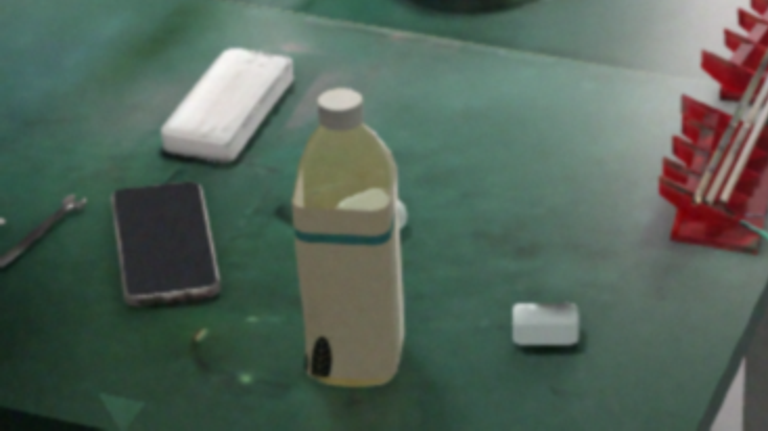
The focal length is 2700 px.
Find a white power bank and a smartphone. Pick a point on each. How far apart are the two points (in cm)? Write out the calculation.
White power bank: at (237, 97), depth ≈ 232.5 cm
Smartphone: at (183, 256), depth ≈ 214.6 cm
Gap in the image plane ≈ 13.0 cm
Depth gap = 232.5 − 214.6 = 17.9 cm
Straight-line distance = √(gap in the image plane² + depth gap²) = √(13.0² + 17.9²) = 22.1 cm
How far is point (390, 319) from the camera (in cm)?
198.5
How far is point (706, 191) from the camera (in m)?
2.202
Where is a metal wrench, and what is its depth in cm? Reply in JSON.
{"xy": [47, 224], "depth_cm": 219.5}
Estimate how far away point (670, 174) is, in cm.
220.4
